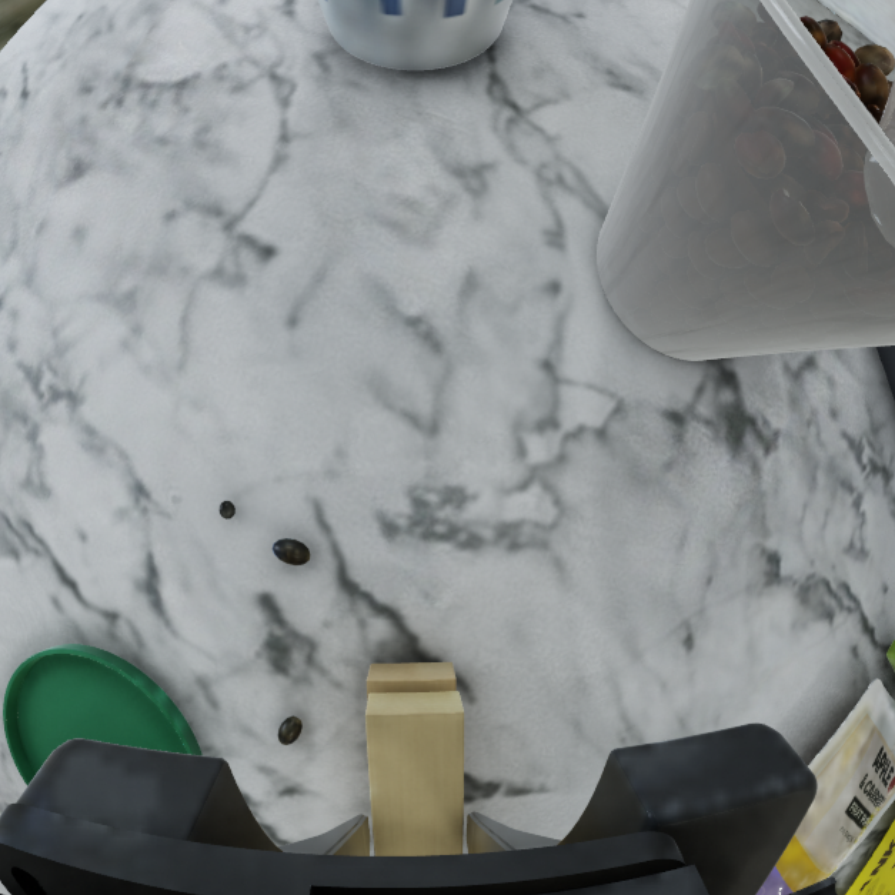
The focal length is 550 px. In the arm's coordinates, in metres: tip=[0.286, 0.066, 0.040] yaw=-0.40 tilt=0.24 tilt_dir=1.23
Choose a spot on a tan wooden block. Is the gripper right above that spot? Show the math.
Tan wooden block: at (394, 673)
Spot straight below the gripper: (417, 809)
Gap right in the image ≈ -0.005 m
Gap up in the image ≈ 0.043 m
Image right, in the arm's axes = (cos(yaw), sin(yaw)) = (cos(-0.40), sin(-0.40)) = (0.921, -0.389)
Image up, in the arm's axes = (-sin(yaw), cos(yaw)) = (0.389, 0.921)
Move = gap right * image right + gap up * image up = -0.005 * (0.921, -0.389) + 0.043 * (0.389, 0.921) = (0.012, 0.042) m
Goal = tip + move = (0.286, 0.066) + (0.012, 0.042) = (0.298, 0.108) m
Length of the move = sqrt(0.012^2 + 0.042^2) = 0.044 m
Lined up (within 0.02 m)? 0.044 >= 0.02, so no
